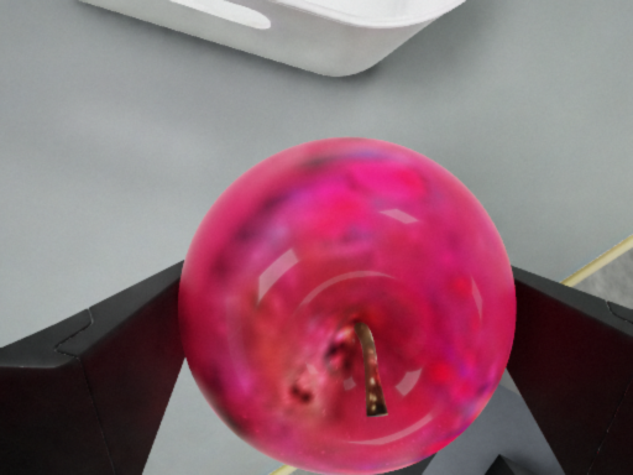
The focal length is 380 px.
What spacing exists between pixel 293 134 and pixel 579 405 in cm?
16.7

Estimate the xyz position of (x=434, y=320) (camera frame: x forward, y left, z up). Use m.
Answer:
(0.072, -0.022, -0.016)

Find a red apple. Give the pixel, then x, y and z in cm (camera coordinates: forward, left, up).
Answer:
(388, 354), at (7.7, -1.5, -2.4)

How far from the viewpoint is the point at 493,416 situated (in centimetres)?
24.4

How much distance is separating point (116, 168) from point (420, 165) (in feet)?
0.572

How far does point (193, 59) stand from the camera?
19.1 cm

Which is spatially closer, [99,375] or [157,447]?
[99,375]

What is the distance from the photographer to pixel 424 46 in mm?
199

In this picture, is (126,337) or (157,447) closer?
(126,337)

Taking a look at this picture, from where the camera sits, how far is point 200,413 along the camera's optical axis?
0.225 meters

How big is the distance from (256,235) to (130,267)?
0.165m

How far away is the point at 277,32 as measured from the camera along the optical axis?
14.6 centimetres

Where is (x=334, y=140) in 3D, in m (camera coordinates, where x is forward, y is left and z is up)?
(0.085, -0.004, 0.022)

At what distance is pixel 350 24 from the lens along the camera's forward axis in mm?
115

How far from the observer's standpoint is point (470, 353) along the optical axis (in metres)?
0.073

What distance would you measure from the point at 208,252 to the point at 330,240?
0.98 inches

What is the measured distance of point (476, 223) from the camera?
0.075m

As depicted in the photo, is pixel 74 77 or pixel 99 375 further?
pixel 74 77
